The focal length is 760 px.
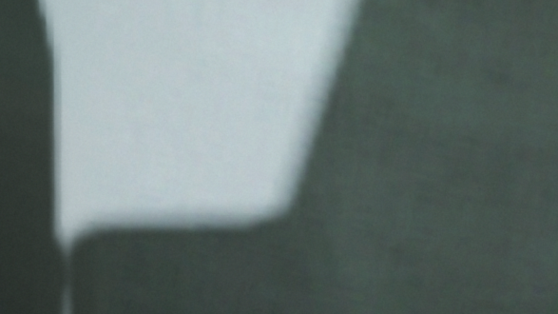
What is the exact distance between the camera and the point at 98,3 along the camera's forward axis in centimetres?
9.9

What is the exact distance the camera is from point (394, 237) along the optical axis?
10.1cm

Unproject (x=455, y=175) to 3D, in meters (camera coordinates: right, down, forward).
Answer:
(0.023, 0.002, 0.099)

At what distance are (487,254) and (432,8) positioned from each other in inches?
1.30

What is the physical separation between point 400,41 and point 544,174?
0.025m

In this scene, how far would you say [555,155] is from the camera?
98mm

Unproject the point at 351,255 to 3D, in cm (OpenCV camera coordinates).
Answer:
(1.0, 1.3, 10.2)

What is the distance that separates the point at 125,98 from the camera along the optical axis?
0.101 m

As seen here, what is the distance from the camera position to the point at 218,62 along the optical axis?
0.325 ft

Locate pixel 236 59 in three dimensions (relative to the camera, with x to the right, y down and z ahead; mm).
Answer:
(-6, -13, 99)

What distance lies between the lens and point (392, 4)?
0.096 metres

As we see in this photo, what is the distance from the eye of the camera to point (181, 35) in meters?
0.099

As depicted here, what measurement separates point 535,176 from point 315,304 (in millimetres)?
34

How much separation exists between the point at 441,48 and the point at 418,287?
0.104ft

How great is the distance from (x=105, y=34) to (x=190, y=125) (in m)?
0.016

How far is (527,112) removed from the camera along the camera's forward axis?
3.82 inches

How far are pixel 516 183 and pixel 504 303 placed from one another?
1.6cm

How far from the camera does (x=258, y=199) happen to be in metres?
0.101
